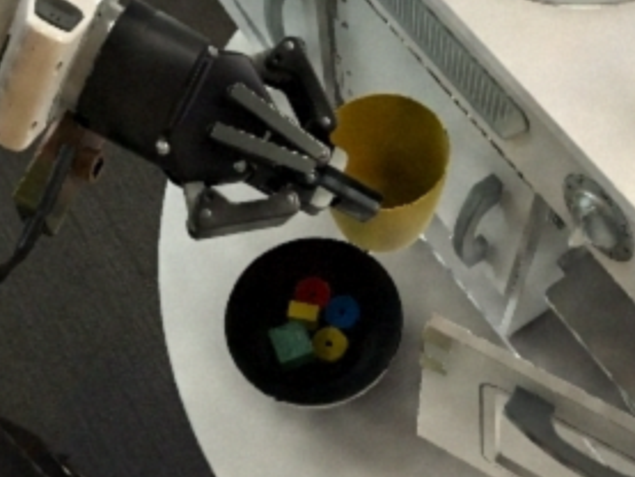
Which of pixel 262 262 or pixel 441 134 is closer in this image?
pixel 441 134

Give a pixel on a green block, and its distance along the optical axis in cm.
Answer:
[289, 347], 91.0 cm

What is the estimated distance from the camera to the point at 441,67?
2.033ft

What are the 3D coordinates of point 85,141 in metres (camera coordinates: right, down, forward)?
(-0.140, -0.059, 0.564)

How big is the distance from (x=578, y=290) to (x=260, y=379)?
1.083 ft

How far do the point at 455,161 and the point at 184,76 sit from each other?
27.3cm

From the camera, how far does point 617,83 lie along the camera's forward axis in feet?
1.718

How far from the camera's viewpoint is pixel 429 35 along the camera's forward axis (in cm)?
60.9

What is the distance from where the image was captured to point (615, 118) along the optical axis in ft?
1.689

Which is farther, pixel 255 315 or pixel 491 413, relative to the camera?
pixel 255 315

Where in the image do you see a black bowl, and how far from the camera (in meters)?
[253, 292], 0.939 meters

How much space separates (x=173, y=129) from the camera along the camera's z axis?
19.68 inches

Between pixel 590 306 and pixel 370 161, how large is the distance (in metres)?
0.216

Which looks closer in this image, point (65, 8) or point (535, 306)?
point (65, 8)

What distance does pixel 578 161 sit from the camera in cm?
52.8

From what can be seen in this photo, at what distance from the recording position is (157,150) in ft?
1.627

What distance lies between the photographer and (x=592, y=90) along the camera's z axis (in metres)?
0.523

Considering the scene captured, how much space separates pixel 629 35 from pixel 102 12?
29.0 centimetres

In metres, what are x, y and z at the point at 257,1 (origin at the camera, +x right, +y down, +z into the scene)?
(-0.057, -0.224, 0.897)
